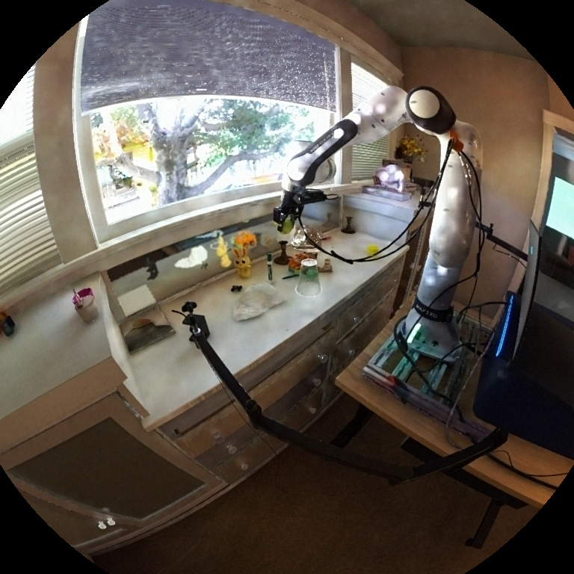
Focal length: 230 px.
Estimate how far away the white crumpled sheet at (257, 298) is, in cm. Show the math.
Actual span ~ 15.8 cm
Opposite edges: (233, 312), (275, 288)
Span in pixels = sqrt((275 - 233)**2 + (312 - 288)**2) = 48 px
Distance from the camera = focal length * actual span / span in pixels = 230 * 15.8 / 48 = 75.7 cm
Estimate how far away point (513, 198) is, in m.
1.160
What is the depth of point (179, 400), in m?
0.459
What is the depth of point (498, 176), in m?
1.194
